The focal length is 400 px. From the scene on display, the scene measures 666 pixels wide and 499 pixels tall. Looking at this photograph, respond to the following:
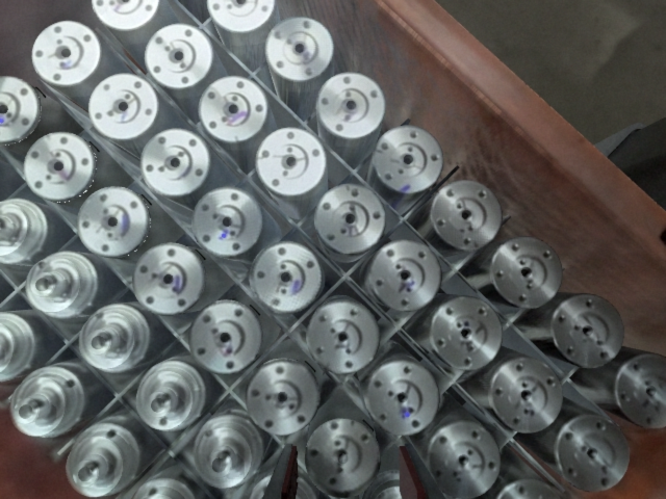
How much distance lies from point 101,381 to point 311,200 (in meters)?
0.160

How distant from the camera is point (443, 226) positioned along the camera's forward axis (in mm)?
213

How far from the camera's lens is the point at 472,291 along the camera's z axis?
0.776 ft

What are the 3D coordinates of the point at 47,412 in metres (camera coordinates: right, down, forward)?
(-0.152, 0.087, 0.212)

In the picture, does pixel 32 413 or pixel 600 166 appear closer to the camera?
pixel 600 166

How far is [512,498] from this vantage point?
0.661 feet

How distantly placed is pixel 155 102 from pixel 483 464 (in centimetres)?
25.9

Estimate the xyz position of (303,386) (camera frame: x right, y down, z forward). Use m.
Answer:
(-0.015, 0.071, 0.206)

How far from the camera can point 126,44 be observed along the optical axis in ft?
0.778

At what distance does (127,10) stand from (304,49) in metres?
0.102

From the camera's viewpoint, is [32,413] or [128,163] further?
[128,163]

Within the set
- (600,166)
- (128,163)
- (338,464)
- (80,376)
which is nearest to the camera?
(600,166)

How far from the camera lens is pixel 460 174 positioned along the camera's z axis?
253mm

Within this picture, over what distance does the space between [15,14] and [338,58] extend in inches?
7.08

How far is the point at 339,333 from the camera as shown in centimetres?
20.8

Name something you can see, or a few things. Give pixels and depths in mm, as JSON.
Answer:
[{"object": "metal cylinder", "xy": [358, 225], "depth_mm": 213}]

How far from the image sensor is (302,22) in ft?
0.732

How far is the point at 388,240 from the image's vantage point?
1.013 feet
